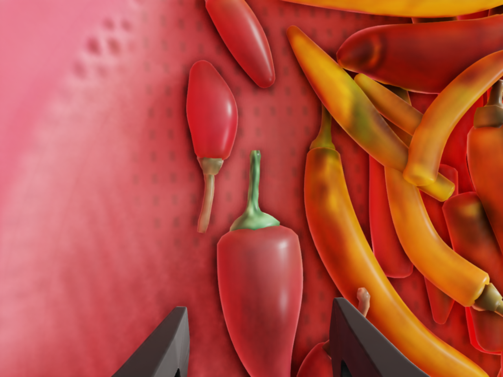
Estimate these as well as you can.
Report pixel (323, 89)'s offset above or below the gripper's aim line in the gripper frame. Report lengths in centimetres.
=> Up: 4.7cm
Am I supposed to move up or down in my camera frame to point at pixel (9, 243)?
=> Up
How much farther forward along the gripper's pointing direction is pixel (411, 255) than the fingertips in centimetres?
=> Roughly 1.8cm
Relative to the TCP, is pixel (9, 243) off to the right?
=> No
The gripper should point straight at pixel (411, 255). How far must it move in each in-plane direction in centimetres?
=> Right: 4.4cm, up: 0.7cm
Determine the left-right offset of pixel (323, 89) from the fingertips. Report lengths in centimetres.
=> Right: 2.0cm
